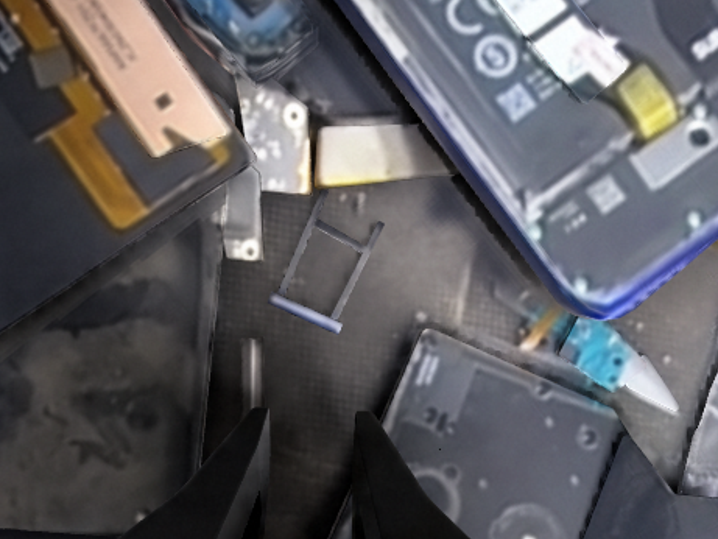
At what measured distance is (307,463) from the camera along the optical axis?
0.130 metres

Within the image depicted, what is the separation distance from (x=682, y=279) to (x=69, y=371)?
0.127 metres

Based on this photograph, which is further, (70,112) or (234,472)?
(70,112)

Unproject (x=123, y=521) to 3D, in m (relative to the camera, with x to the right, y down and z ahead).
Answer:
(-0.045, 0.048, 0.120)

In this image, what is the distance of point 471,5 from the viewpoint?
0.113 m

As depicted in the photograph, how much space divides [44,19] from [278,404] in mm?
86

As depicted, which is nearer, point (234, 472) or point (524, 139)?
point (234, 472)

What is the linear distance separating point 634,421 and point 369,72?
9.2 centimetres

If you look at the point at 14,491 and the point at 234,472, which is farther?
the point at 14,491

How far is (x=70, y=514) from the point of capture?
0.119 m

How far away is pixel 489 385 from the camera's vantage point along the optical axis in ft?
0.419

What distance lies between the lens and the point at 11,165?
114mm

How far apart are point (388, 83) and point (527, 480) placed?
8.7 centimetres

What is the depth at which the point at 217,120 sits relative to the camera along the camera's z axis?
0.384ft

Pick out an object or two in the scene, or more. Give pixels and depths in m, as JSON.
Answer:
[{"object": "small phone component", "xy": [363, 151], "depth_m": 0.130}, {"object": "small bracket", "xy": [239, 204], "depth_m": 0.126}]

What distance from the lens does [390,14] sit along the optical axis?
112mm

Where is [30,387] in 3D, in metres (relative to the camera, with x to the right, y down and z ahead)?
(-0.063, 0.022, 0.120)

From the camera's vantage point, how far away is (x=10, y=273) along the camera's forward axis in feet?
0.371
